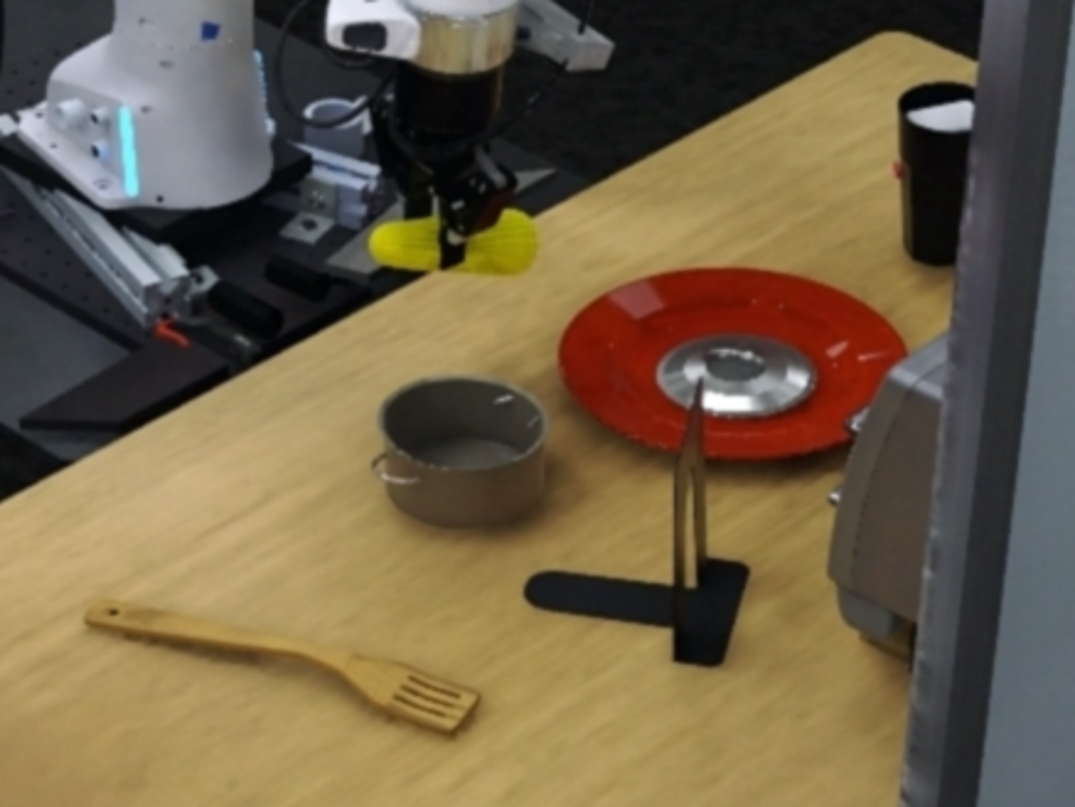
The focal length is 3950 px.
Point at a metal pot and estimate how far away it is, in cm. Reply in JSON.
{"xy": [468, 441], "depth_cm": 282.9}
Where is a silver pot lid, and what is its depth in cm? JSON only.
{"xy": [753, 360], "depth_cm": 290.0}
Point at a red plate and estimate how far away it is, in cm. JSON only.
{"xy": [783, 303], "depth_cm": 296.7}
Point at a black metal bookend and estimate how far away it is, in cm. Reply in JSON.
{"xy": [660, 604], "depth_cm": 266.2}
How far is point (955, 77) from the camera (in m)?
3.300
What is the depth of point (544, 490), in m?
2.782
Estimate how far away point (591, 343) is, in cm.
291.6
